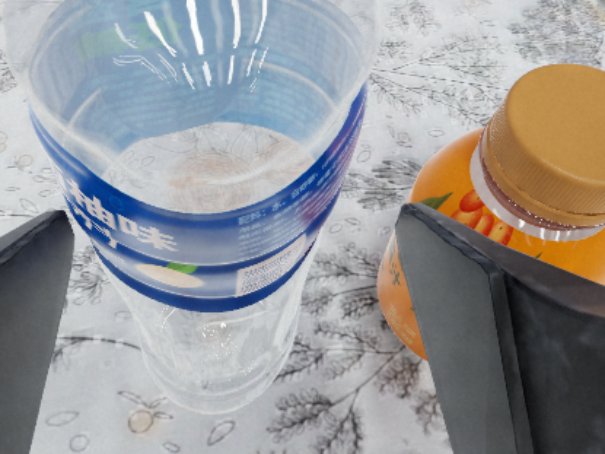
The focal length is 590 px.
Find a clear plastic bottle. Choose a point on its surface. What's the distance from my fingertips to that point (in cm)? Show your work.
Where the fingertips would meet: at (230, 200), depth ~ 14.7 cm
Clear plastic bottle: at (232, 101), depth ~ 7.2 cm
Forward = object depth - fingertip depth = 7.2 - 14.7 = -7.5 cm
Right of the fingertips ~ 0.4 cm
Down from the fingertips ~ -1.6 cm
Total distance = sqrt(forward**2 + right**2 + down**2) = sqrt((-7.5)**2 + 0.4**2 + (-1.6)**2) = 7.7 cm
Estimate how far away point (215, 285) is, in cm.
13.1
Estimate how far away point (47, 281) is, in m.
0.13
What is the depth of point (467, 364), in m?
0.12
